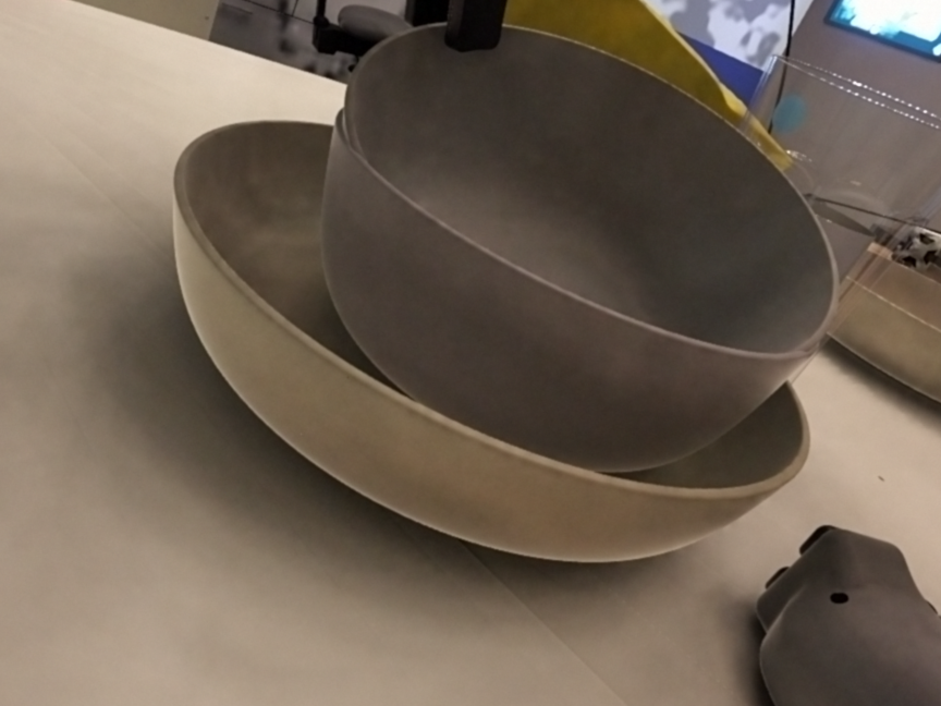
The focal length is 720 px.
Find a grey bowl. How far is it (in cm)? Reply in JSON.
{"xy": [614, 379], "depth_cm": 17.5}
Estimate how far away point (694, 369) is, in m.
0.174
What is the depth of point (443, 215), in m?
0.295
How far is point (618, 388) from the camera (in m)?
0.177
